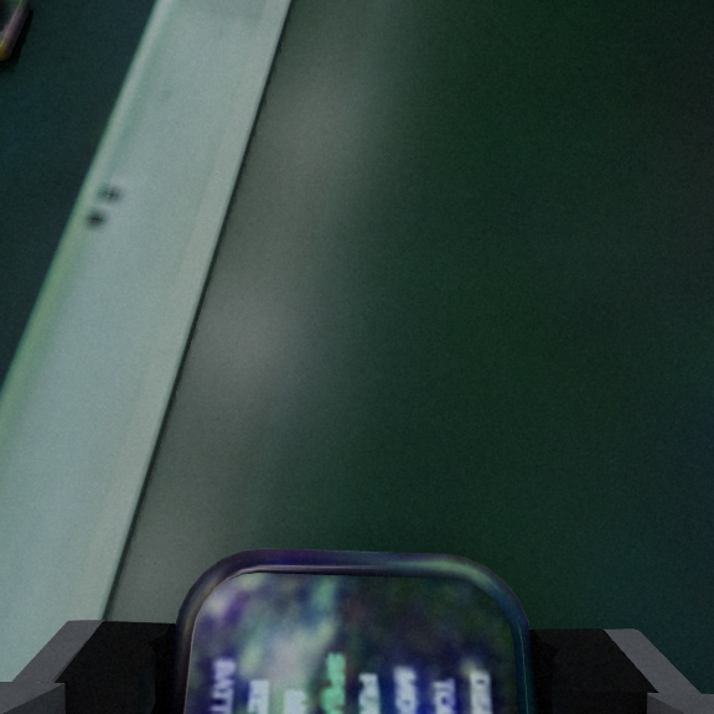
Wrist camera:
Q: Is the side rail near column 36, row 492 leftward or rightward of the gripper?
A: Left.
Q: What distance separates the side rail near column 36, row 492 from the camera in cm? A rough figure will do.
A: 15 centimetres.
